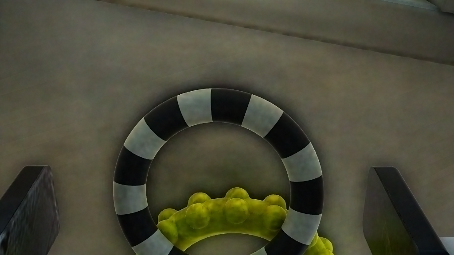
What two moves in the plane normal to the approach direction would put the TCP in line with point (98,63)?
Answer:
1.3 inches left / 1.3 inches up.
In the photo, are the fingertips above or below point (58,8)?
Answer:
Below.
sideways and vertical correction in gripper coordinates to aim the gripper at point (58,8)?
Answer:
1.6 inches left / 1.9 inches up.
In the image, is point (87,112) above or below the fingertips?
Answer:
Above.
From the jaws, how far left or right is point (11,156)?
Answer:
2.5 inches left.
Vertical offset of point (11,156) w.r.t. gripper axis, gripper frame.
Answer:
0.1 inches up.
